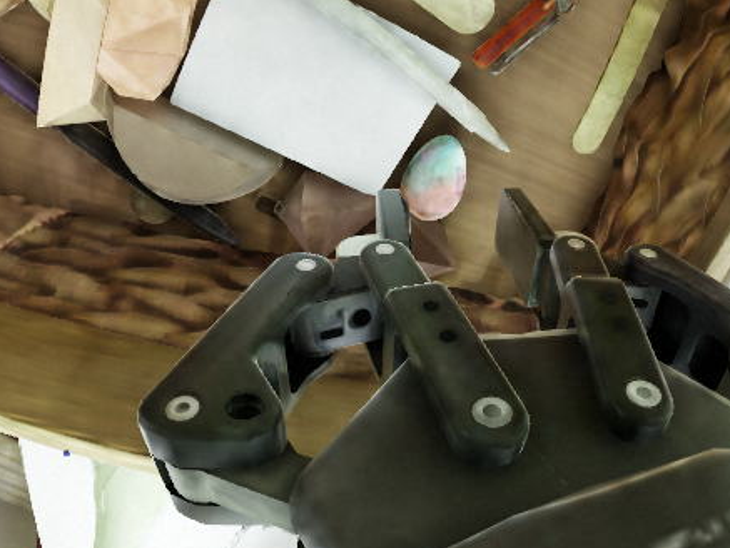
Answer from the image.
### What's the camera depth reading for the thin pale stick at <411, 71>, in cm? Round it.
around 17 cm

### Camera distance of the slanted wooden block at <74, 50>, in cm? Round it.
around 15 cm

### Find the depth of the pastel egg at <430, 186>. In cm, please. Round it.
around 20 cm

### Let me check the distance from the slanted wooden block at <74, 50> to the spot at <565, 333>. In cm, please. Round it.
around 17 cm

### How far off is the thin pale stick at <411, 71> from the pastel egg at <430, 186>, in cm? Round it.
around 5 cm

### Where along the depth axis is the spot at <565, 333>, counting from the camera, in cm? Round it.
around 10 cm

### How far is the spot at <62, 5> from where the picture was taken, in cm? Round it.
around 14 cm

